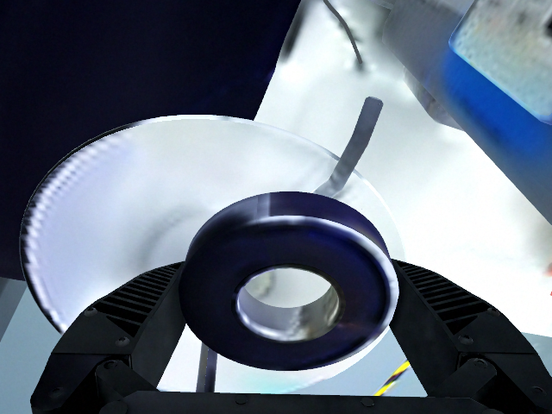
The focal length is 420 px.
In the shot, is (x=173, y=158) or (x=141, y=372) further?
(x=173, y=158)

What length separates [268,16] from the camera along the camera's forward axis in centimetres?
22.9

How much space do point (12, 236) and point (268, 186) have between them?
0.208 meters

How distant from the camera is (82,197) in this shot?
185 mm

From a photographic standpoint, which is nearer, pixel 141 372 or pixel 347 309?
pixel 141 372

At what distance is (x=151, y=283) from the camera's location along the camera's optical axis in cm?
15.4

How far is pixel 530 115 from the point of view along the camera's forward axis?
0.405ft

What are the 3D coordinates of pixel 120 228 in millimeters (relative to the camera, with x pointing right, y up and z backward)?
(-72, -10, -194)

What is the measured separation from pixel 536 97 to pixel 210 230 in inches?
4.25

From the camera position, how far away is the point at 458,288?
0.151 meters

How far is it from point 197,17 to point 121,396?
0.610 feet

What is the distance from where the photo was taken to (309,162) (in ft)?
0.570

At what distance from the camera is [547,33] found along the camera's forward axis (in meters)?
0.113

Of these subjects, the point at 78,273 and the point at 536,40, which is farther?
the point at 78,273

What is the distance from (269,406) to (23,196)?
0.247 m

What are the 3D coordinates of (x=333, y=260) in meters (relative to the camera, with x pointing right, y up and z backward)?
(0.021, -0.019, -0.152)

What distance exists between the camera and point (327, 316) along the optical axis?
175 millimetres

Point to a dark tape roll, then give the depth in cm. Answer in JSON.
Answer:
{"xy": [278, 229], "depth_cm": 14.4}
